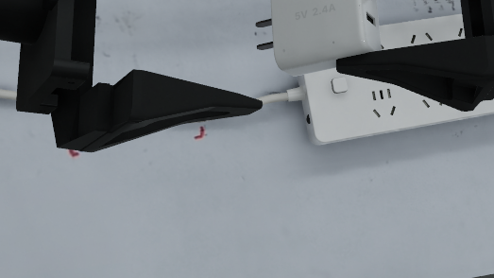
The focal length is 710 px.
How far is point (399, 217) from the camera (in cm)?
58.8
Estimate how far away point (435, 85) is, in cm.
37.5
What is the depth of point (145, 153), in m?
0.554
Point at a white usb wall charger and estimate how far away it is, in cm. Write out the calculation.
Pixel: (336, 29)
Endpoints: (273, 34), (376, 6)
Apparent size = √((376 - 273)² + (34 - 6)²) = 107 px
Actual size ≈ 5.5 cm
Distance from the camera = focal length · actual size / apparent size = 710 · 5.5 / 107 = 36.5 cm
